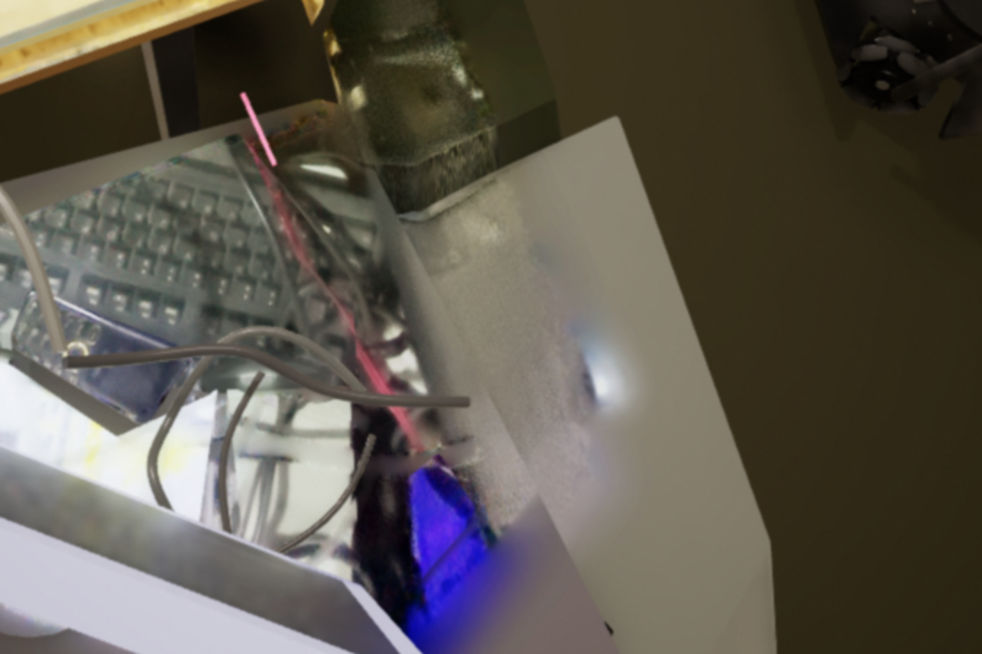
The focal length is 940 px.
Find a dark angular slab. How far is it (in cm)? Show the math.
Position in the image: (430, 120)
Edges: (344, 110), (537, 42)
Apparent size = sqrt((537 - 344)**2 + (110 - 42)**2) = 205 px
Physical size ~ 18.3 cm
Depth = focal length * physical size / apparent size = 940 * 18.3 / 205 = 83.9 cm
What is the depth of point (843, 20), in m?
1.258
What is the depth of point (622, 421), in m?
0.809
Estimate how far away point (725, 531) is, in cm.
80.9
